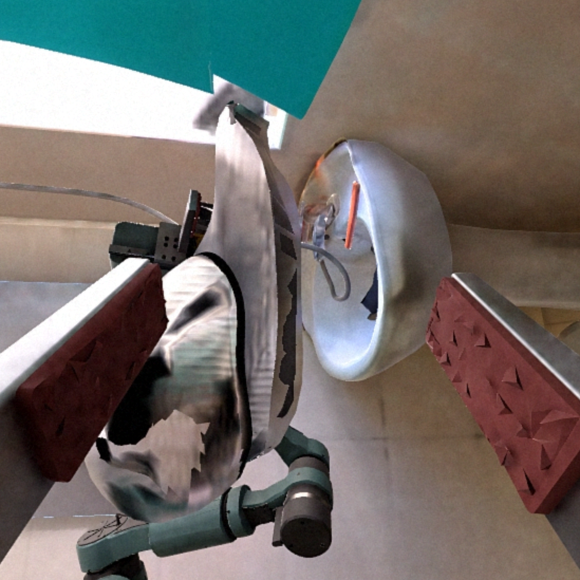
Estimate, in the real 3D scene, the distance from the orange handle at pixel 355,192 to the metallic tap at pixel 329,213. (Unit: millimeters) Tell me briefly.
That's roughly 141 millimeters.
Estimate, in the real 3D scene, the distance from point 501,142 to point 242,450. (Unit: millimeters) Tell me briefly.
That's roughly 691 millimeters.
Estimate, in the real 3D scene, the distance from point 314,234 to point 190,201. (Unit: millimeters) Tell me briefly.
That's roughly 532 millimeters.
Estimate, in the real 3D scene, the distance from point 430,141 to point 463,436. (Unit: millimeters) Tell me briefly.
That's roughly 814 millimeters.
The orange handle at pixel 355,192 and the metallic tap at pixel 329,213: which of them is farther from the lens? Tell me briefly.
The metallic tap is the farther one.
Camera-wise, point 430,141 or point 190,201, which is closer? Tell me briefly.
Point 190,201 is closest.
Where along the depth axis is point 314,234, counting from the camera? (Unit: millimeters) Tell me briefly.
Approximately 747 millimeters.
Tell me how far into the scene point 501,142 sits, measured from the camera. (Unit: millimeters) Tell me briefly.
Maybe 607 millimeters.
